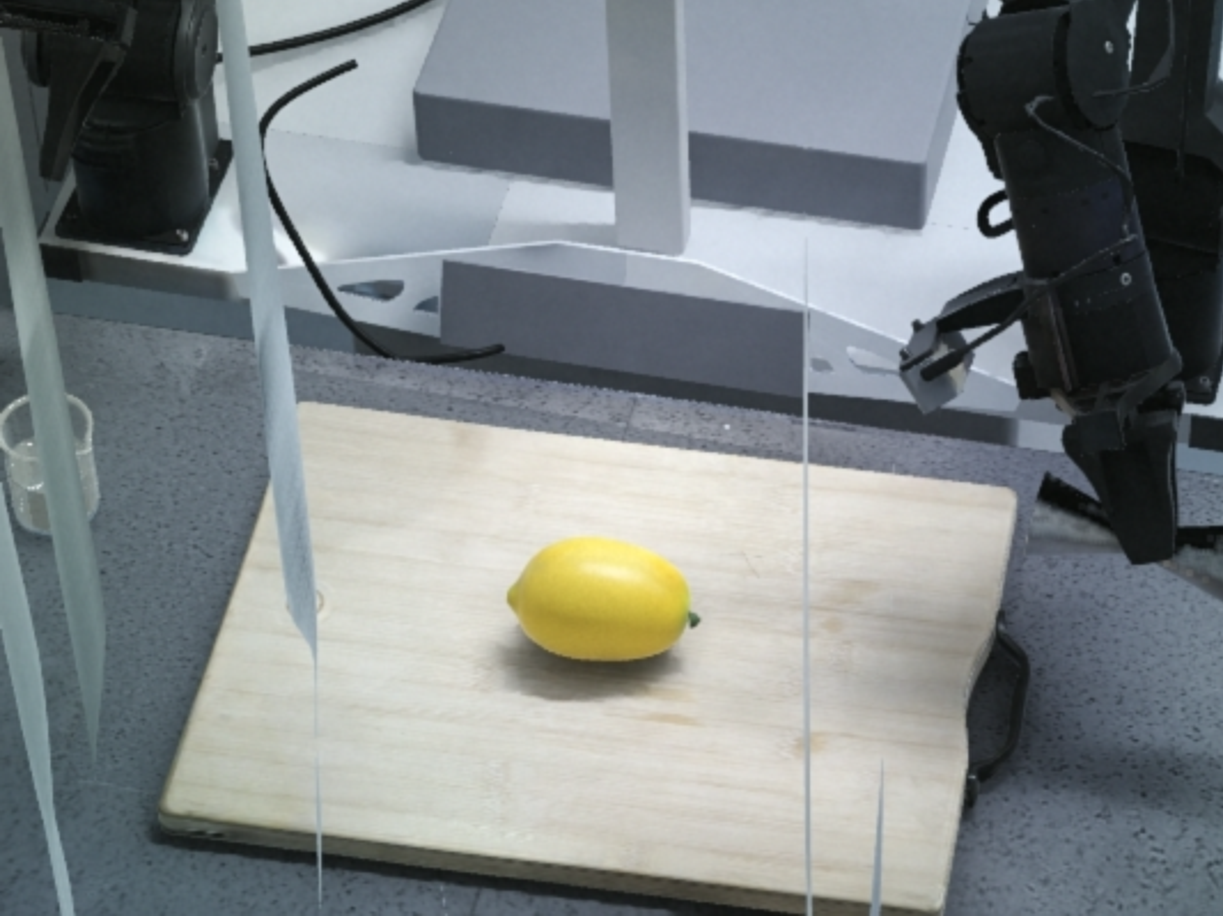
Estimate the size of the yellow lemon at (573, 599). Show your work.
Actual span ≈ 8.9 cm
Endpoints: (507, 599), (690, 599)
Apparent span = 690 − 507 = 183 px
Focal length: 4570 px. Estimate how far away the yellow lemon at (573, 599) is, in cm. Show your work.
Depth = focal length × actual span / apparent span = 4570 × 8.9 / 183 = 222.3 cm
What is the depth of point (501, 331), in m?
2.568
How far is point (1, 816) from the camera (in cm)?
219.0
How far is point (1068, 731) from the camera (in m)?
2.218
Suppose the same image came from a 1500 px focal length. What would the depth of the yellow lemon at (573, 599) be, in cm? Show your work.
Depth = focal length × actual span / apparent span = 1500 × 8.9 / 183 = 73.0 cm
